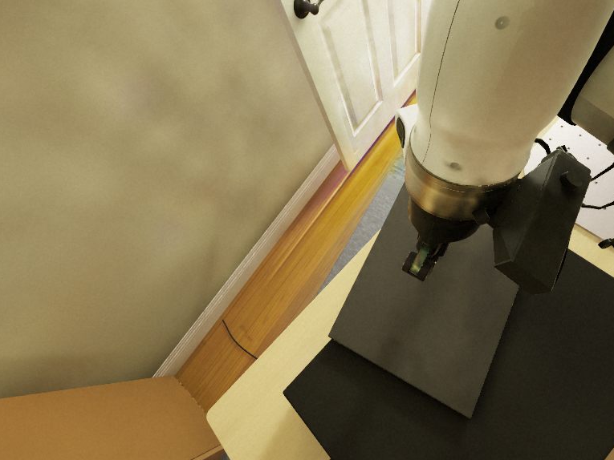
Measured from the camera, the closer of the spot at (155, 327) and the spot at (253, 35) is the spot at (253, 35).
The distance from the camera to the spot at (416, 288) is 462mm.
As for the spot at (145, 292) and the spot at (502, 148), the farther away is the spot at (145, 292).
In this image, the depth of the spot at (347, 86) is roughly 1253mm.
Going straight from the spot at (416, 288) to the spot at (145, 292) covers 1093mm.
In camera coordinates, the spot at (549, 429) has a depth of 364mm.
